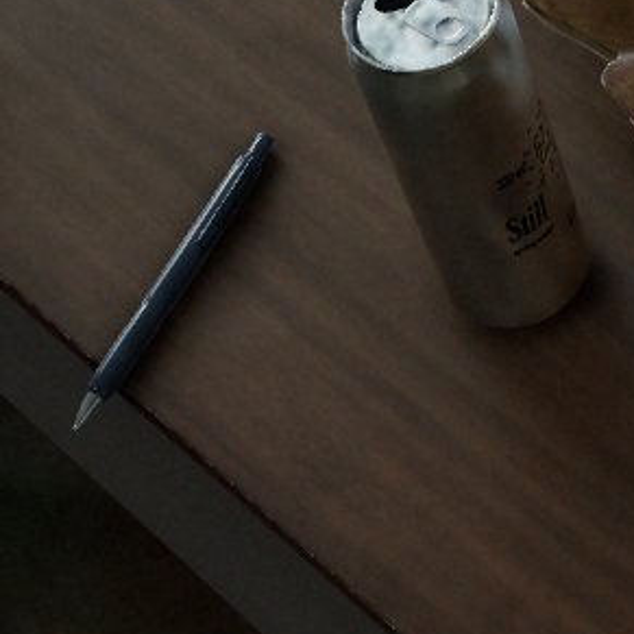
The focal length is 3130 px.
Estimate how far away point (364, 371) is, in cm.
112.9
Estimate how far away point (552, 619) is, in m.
1.059
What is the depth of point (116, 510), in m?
1.596
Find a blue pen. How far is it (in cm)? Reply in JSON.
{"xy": [192, 258], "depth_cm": 115.9}
